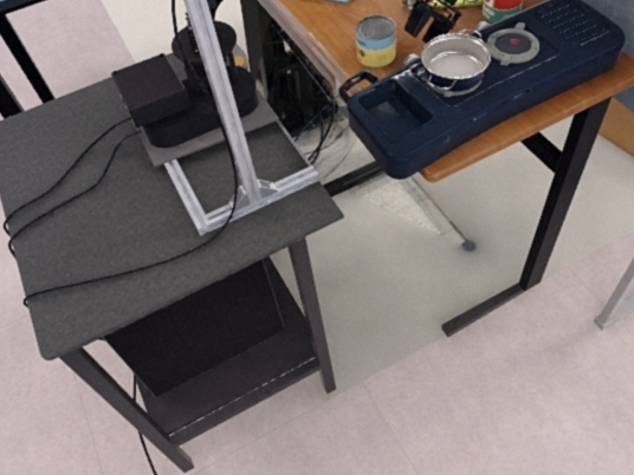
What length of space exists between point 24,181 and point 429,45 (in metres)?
0.682

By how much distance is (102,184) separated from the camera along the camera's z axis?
959 mm

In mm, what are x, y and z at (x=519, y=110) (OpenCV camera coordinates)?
(303, -190, 894)

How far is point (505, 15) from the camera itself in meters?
1.010

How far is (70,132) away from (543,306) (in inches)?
44.04

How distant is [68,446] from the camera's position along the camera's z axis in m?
1.381

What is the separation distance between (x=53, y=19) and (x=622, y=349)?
91.24 inches

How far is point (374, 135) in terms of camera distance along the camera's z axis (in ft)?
2.782

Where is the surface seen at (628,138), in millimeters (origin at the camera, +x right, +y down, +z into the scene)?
(870, -276, 1668)

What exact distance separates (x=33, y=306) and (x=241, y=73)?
0.485 meters

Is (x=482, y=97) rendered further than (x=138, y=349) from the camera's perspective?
No

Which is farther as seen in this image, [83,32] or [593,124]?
[83,32]

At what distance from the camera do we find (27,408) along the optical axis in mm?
1444

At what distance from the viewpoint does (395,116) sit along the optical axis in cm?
90.9

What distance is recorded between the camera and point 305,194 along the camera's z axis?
2.970ft

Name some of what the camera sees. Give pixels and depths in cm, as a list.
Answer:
- pot (461, 54): 91.0 cm
- dark blue toy stove (394, 128): 89.5 cm

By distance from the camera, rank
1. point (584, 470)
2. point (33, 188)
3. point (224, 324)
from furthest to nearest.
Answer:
point (584, 470) > point (224, 324) > point (33, 188)

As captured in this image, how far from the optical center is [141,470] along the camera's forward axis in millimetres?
1331
